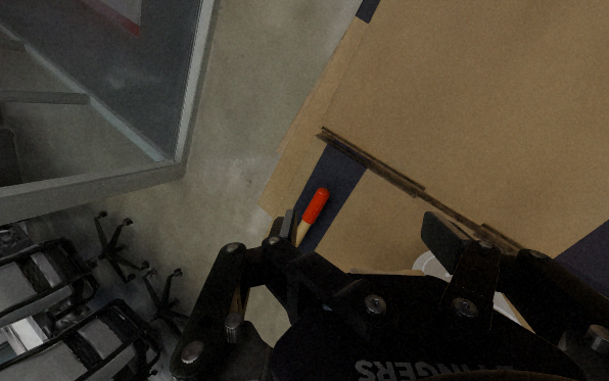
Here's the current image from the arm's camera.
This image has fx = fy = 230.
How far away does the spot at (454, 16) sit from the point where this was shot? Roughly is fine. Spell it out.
eighteen centimetres
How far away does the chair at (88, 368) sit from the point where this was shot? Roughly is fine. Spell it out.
one hundred thirty-two centimetres
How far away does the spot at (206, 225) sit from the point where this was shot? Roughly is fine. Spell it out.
one hundred fifty-six centimetres
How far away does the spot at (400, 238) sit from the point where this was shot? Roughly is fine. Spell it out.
twenty-five centimetres
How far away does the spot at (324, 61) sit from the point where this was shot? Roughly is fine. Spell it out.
ninety-two centimetres
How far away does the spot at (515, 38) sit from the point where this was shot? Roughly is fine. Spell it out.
seventeen centimetres
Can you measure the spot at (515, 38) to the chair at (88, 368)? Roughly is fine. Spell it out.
two hundred twelve centimetres
